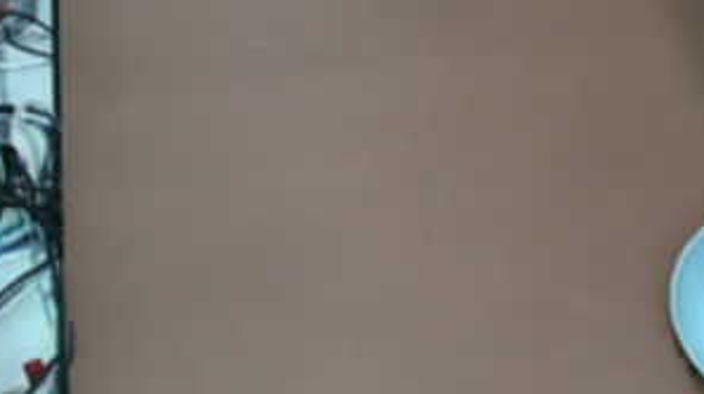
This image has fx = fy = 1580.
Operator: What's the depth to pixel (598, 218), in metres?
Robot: 1.26 m
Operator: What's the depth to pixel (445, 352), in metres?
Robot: 1.20 m
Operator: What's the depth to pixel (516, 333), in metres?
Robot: 1.20 m
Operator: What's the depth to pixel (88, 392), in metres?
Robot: 1.20 m
